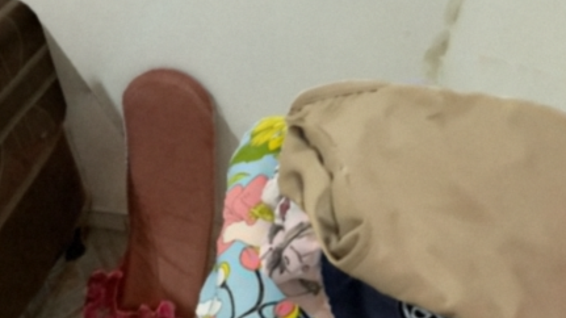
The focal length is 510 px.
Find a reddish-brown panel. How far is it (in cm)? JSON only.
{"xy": [159, 208], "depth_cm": 140.2}
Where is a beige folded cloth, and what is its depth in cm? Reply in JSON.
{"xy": [422, 189], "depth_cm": 27.0}
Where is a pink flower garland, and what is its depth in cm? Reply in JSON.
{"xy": [103, 302], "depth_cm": 141.0}
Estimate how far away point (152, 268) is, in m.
1.417
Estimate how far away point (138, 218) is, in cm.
144.1
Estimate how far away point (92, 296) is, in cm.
142.2
